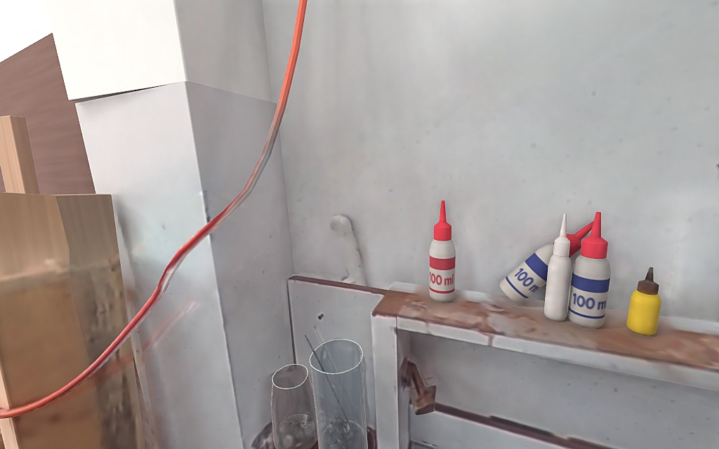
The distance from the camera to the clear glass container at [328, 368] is 50.8 centimeters.
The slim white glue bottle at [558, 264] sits 38.0 centimeters from the camera.
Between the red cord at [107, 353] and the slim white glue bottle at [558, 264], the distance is 55.0 centimeters.
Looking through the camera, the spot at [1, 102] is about 89.0 centimeters away.
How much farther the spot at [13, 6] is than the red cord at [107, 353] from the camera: 77.3 centimeters.
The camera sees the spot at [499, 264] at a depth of 46.8 centimeters.
